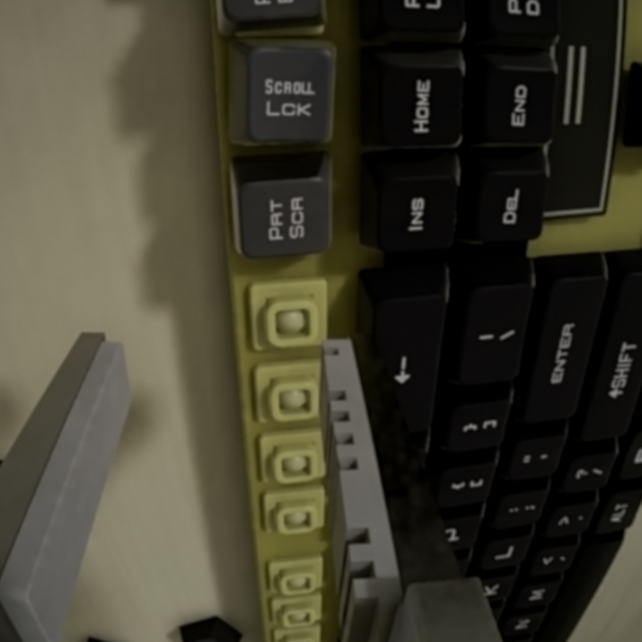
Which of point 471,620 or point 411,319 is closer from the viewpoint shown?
point 471,620

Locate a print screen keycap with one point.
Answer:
(269, 222)

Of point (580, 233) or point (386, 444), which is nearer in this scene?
point (386, 444)

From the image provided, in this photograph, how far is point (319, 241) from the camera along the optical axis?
0.102m

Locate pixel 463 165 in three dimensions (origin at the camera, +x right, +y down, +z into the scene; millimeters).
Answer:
(27, -28, 105)

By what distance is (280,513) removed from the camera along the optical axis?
0.140 meters

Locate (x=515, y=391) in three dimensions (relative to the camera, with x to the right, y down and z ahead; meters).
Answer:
(0.045, 0.017, 0.134)

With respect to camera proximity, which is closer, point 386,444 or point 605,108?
point 386,444

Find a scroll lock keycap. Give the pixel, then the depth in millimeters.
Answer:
(276, 86), 88 millimeters

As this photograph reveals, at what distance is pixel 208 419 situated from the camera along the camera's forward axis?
0.500 feet

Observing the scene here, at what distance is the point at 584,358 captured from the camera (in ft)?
0.417

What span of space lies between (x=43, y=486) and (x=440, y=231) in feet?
0.249

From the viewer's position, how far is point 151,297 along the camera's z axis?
0.437 ft

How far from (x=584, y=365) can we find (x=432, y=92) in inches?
2.91

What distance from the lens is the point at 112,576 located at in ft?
0.608

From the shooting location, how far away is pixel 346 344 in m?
0.082

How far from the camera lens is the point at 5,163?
0.114m

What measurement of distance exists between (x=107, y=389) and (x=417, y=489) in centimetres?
4.1
